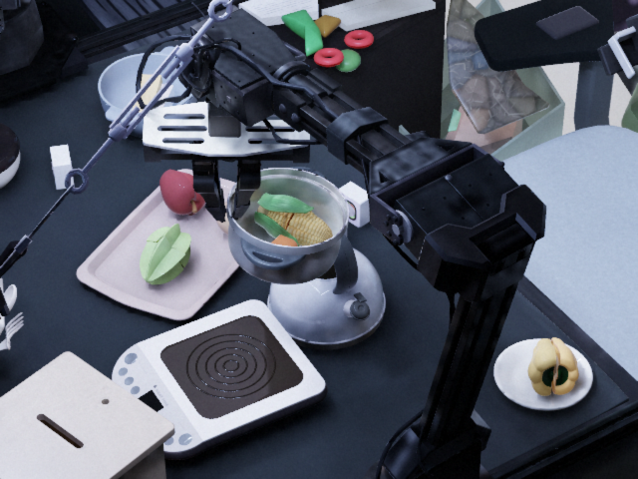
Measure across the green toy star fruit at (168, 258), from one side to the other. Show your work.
True size ≈ 5.2 cm
Edge pixels: (147, 238), (181, 271)
Size in the image = sqrt((181 - 147)^2 + (271 - 238)^2) = 47 px
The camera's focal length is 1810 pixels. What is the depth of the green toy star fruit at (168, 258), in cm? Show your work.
Depth = focal length * true size / size in the image = 1810 * 5.2 / 47 = 200.3 cm
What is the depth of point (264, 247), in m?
1.66
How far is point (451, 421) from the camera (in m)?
1.48
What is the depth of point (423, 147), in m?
1.37
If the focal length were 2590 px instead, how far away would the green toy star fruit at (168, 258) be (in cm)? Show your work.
Depth = focal length * true size / size in the image = 2590 * 5.2 / 47 = 286.6 cm
